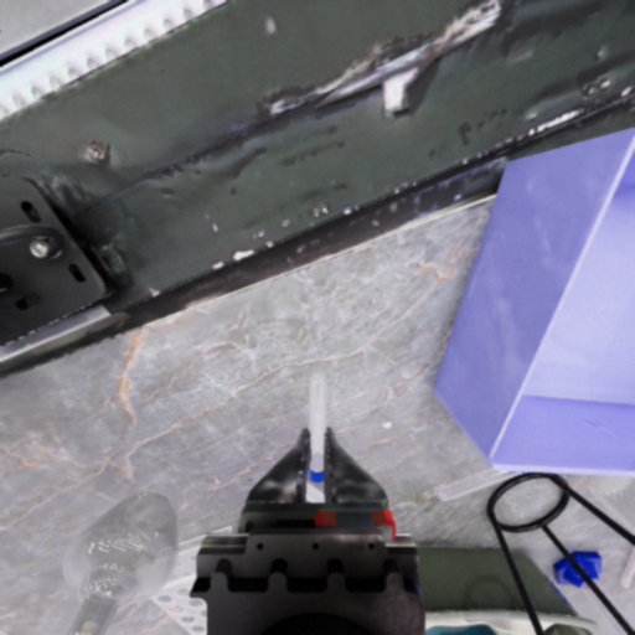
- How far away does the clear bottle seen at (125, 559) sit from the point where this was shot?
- The clear bottle seen at (125, 559) sits 192 mm from the camera.
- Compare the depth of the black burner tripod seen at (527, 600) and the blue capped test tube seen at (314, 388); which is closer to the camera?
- Depth-wise, of the black burner tripod seen at (527, 600) and the blue capped test tube seen at (314, 388), the nearer is the blue capped test tube.
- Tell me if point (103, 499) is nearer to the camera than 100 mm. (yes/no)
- No
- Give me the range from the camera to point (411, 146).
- The camera sees point (411, 146) at a depth of 164 mm.
